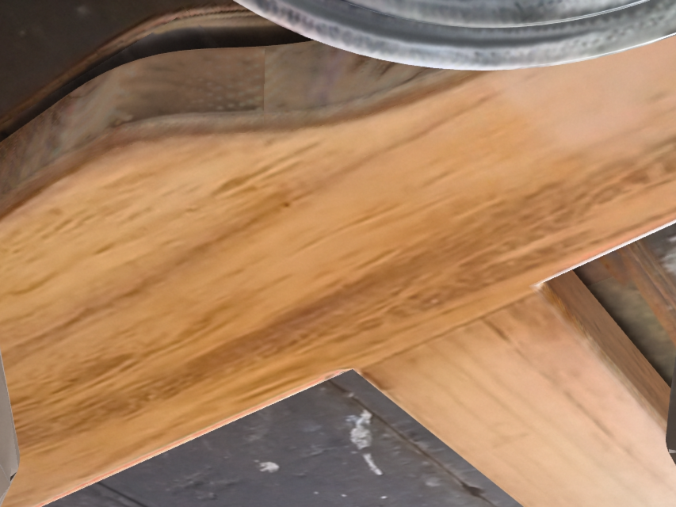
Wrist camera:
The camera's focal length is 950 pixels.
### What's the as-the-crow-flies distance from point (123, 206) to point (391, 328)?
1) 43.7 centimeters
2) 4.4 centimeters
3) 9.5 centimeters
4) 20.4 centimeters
3

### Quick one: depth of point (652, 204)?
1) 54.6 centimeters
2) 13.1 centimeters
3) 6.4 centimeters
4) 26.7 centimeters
4

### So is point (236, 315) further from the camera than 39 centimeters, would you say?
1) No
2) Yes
1

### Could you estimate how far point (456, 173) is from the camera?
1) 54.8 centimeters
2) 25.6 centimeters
2

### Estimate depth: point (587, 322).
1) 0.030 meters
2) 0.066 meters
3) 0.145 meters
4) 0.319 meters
4

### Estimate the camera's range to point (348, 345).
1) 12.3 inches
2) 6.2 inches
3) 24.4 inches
1

